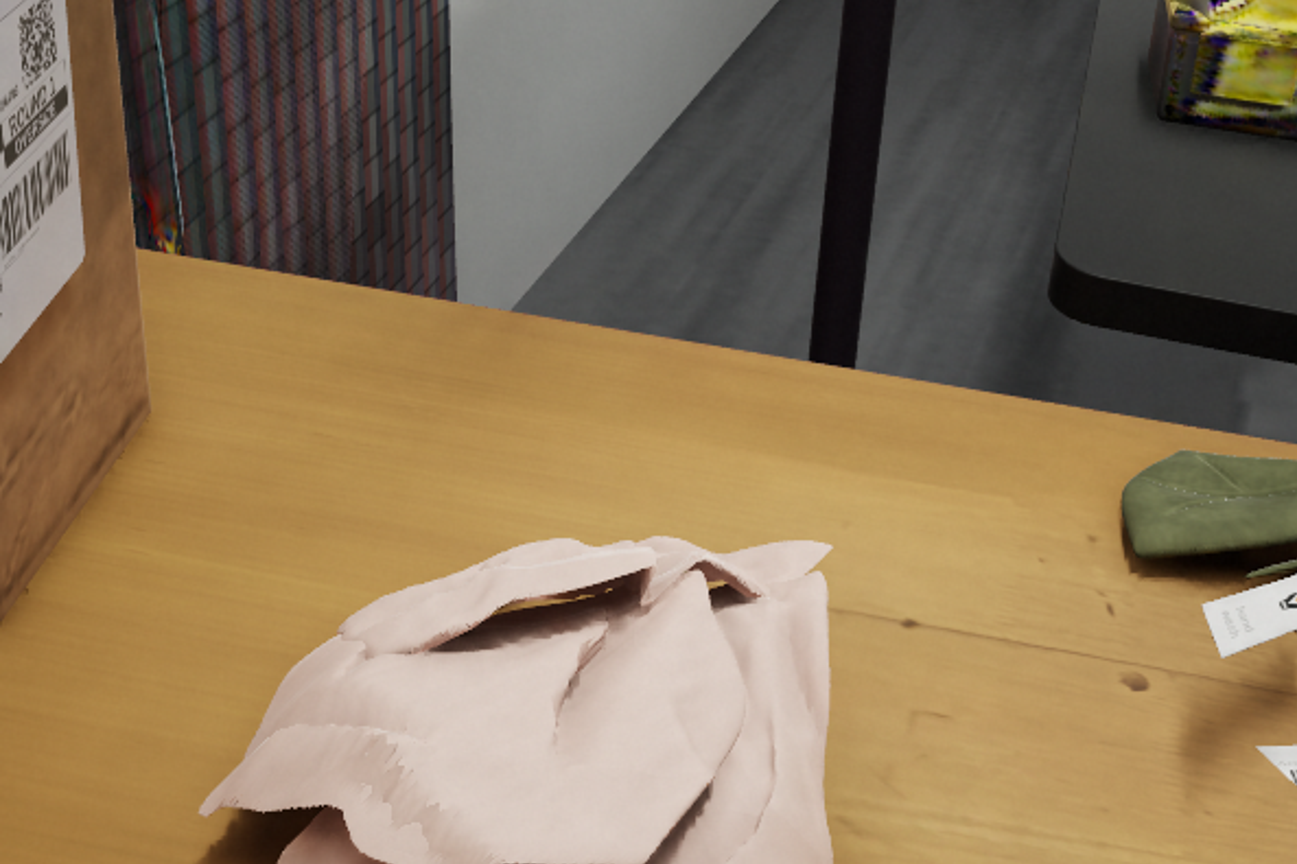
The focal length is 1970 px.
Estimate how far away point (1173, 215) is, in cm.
79.8
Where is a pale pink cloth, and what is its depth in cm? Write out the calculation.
Position in the image: (497, 777)
Endpoints: (304, 829), (828, 829)
Size in the image = 828 - 304 = 524 px
Real size ~ 12.8 cm
Distance from the camera = focal length * real size / size in the image = 1970 * 12.8 / 524 = 48.1 cm
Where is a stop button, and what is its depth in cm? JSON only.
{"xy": [1247, 12], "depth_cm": 84.5}
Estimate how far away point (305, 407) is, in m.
0.69
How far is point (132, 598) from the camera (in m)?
0.59
